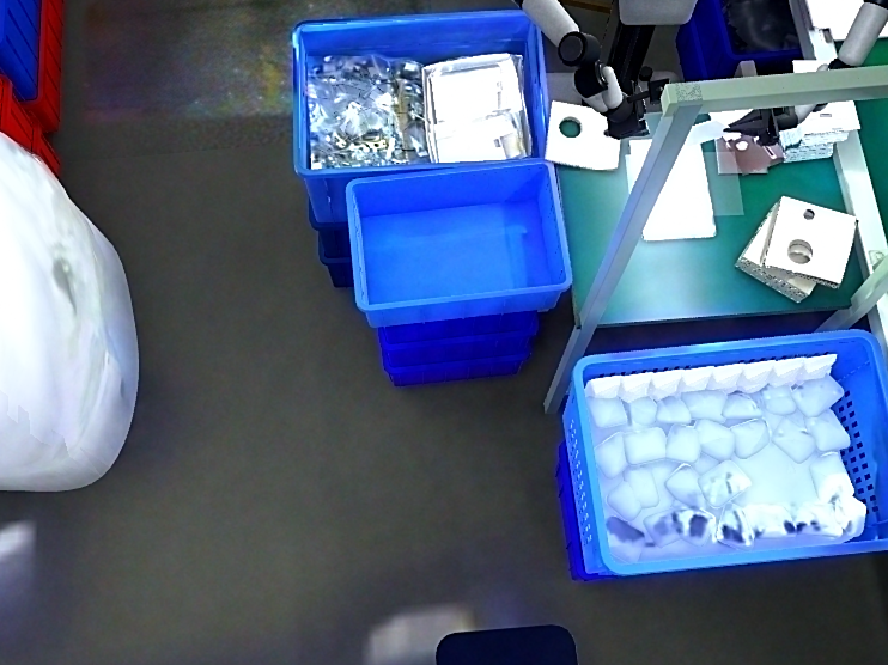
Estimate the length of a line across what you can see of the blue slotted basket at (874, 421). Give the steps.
True span ≈ 45.4 cm
Edge pixels: (732, 341), (754, 563)
Span in pixels = √((754 - 732)² + (563 - 341)²) = 223 px
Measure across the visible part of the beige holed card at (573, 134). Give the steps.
True span ≈ 16.7 cm
Edge pixels: (549, 130), (619, 143)
Span in pixels = √((619 - 549)² + (143 - 130)²) = 71 px
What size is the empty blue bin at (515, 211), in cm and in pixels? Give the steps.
True span ≈ 48.8 cm
Edge pixels: (351, 255), (564, 232)
Span in pixels = √((564 - 351)² + (255 - 232)²) = 214 px
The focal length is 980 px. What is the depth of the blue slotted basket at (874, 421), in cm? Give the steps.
Depth = focal length × true span / span in pixels = 980 × 45.4 / 223 = 199.5 cm
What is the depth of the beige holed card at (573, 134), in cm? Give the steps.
Depth = focal length × true span / span in pixels = 980 × 16.7 / 71 = 230.5 cm
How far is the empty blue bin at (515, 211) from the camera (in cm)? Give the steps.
Depth = focal length × true span / span in pixels = 980 × 48.8 / 214 = 223.5 cm
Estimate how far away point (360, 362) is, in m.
2.974
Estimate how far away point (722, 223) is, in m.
2.257
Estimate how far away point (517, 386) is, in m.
2.934
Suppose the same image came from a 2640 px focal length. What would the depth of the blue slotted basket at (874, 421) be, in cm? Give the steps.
Depth = focal length × true span / span in pixels = 2640 × 45.4 / 223 = 537.5 cm
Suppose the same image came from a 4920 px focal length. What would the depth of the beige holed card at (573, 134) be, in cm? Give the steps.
Depth = focal length × true span / span in pixels = 4920 × 16.7 / 71 = 1157.2 cm
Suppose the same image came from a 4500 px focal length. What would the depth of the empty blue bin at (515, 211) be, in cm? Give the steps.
Depth = focal length × true span / span in pixels = 4500 × 48.8 / 214 = 1026.2 cm
